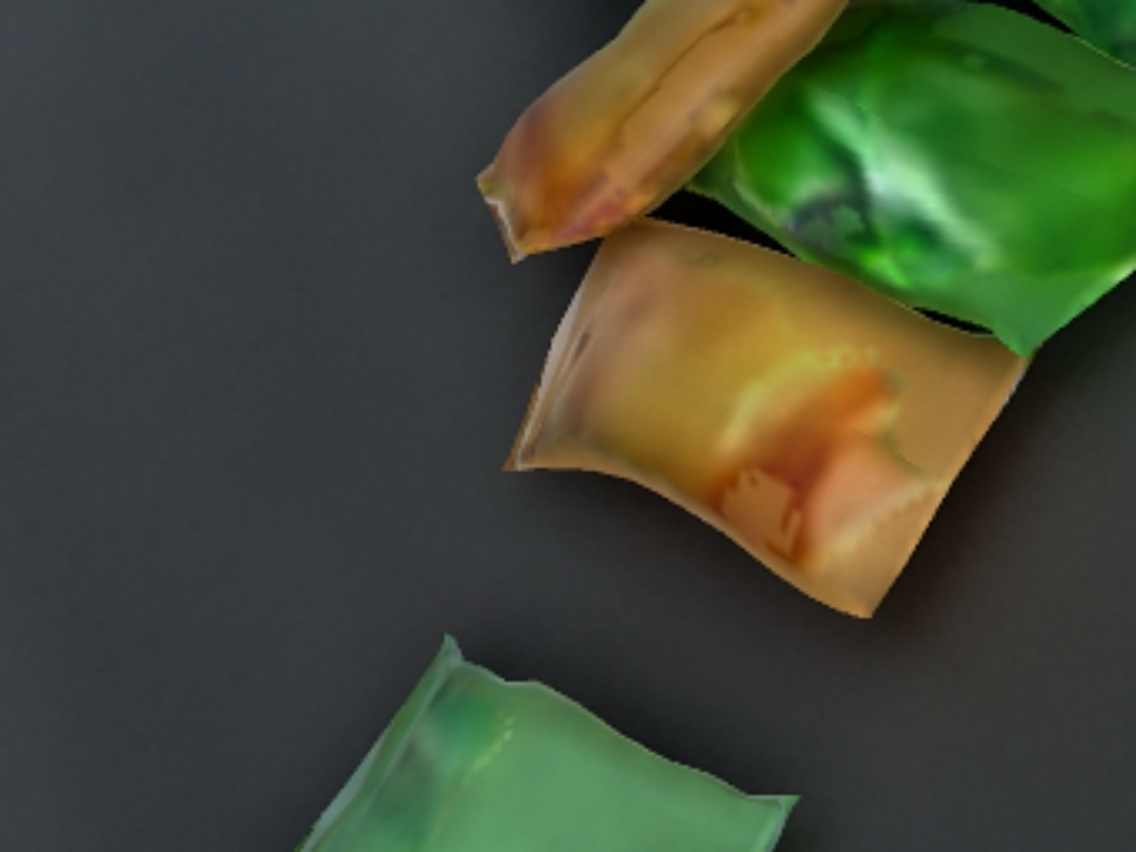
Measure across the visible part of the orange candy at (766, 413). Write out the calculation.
Actual size ≈ 2.5 cm
Edge pixels: (718, 529), (828, 267)
Apparent size = √((828 − 718)² + (529 − 267)²) = 284 px
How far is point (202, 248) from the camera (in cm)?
28.2
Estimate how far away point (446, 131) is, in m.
0.273
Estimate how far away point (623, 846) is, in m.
0.200
